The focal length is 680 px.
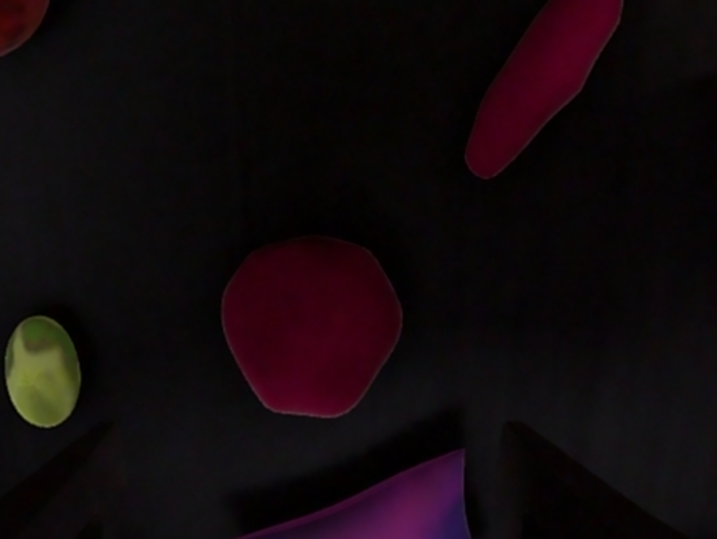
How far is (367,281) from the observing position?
0.468 ft

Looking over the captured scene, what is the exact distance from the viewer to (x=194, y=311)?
15.9 cm

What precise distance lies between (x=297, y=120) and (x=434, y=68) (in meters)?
0.031

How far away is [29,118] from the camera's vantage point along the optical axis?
0.470 feet

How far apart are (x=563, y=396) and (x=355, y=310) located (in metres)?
0.065

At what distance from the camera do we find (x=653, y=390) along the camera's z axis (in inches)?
6.83

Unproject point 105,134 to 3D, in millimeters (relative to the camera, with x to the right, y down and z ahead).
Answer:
(-56, -30, 146)

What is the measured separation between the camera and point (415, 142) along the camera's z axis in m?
0.152

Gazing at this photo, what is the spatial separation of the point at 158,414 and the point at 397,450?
61mm

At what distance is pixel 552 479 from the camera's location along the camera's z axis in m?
0.093

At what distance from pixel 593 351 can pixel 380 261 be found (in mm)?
57

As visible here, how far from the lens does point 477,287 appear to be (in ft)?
0.533

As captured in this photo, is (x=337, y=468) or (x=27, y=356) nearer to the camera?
(x=27, y=356)

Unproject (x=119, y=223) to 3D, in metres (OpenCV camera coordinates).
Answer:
(-0.055, -0.011, 0.151)

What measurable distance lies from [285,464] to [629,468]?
0.288 ft

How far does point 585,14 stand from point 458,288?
6.3 centimetres

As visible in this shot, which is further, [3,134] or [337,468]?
[337,468]

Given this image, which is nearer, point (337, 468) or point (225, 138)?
point (225, 138)

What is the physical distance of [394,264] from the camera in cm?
15.9

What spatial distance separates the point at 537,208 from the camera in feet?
0.518

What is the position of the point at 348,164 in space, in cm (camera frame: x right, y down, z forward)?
(-0.3, -2.3, 15.2)
